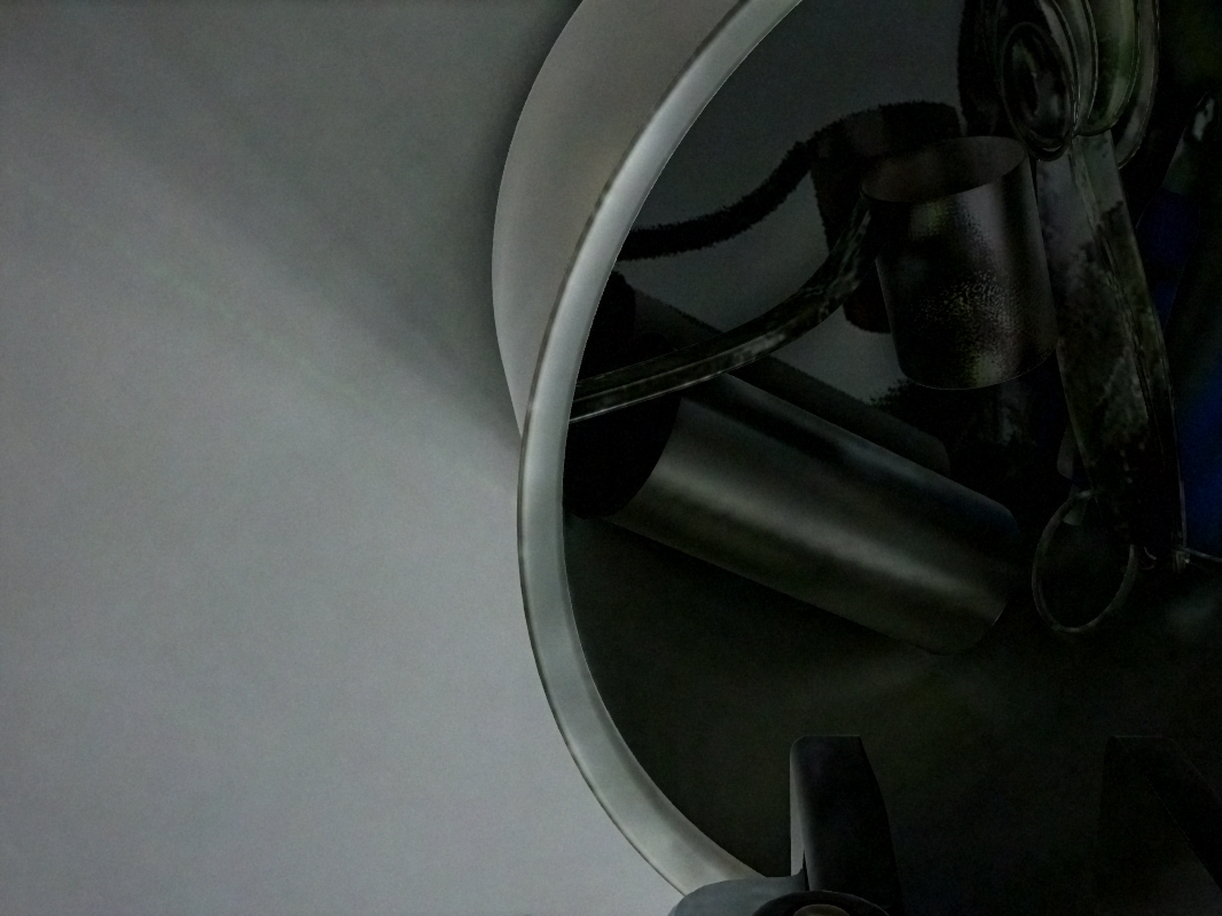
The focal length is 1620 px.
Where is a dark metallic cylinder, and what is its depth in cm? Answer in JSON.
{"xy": [774, 479], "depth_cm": 28.1}
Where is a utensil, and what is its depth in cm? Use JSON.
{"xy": [1104, 296], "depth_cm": 29.0}
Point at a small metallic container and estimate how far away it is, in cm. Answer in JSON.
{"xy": [974, 313], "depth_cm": 28.3}
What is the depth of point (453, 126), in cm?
27.9
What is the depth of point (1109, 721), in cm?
29.6
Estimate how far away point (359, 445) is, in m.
0.297
